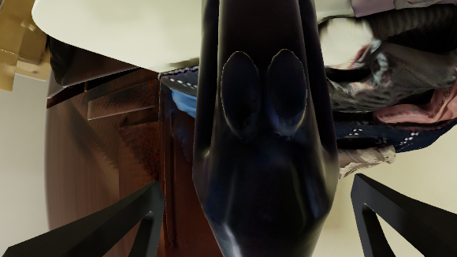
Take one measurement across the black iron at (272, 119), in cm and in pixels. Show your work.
Actual size: about 7.7 cm
Endpoints: (195, 119), (333, 119)
Apparent size = 333 - 195 = 138 px
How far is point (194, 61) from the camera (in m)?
0.372
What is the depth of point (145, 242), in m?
0.091
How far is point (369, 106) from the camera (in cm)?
28.2
